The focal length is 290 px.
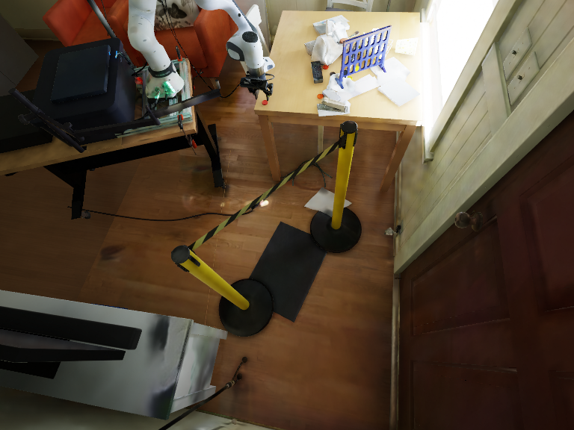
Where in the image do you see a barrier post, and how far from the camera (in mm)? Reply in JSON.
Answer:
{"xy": [252, 307], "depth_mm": 1814}

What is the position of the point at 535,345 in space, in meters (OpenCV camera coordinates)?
(0.536, 0.281, 0.632)

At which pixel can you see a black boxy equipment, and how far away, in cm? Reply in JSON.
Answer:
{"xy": [89, 80], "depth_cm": 148.3}

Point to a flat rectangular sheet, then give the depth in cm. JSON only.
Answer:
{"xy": [382, 77], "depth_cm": 162.3}

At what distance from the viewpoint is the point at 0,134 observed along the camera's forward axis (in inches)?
62.47

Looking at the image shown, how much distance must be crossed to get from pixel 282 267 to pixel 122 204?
4.508 feet

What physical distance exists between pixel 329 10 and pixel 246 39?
1.506 m

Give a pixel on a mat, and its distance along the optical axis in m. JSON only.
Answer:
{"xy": [286, 248], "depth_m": 2.027}

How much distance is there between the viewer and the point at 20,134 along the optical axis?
1573mm

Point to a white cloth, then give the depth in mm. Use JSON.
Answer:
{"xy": [332, 51], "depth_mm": 1692}

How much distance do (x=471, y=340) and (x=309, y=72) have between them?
151.9 cm

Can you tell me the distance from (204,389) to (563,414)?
1478 millimetres

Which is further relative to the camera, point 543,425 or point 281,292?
point 281,292

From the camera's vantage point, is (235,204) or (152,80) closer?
(152,80)

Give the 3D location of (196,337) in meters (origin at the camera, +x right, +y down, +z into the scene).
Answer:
(-0.427, 0.579, 1.389)

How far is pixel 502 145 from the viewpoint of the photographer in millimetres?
796

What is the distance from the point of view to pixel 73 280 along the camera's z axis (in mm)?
2064

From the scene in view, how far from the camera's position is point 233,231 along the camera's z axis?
2.124 meters

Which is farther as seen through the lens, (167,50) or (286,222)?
(167,50)

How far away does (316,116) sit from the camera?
1575mm

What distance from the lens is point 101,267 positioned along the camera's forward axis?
6.850ft

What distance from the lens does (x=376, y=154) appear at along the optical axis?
7.568ft
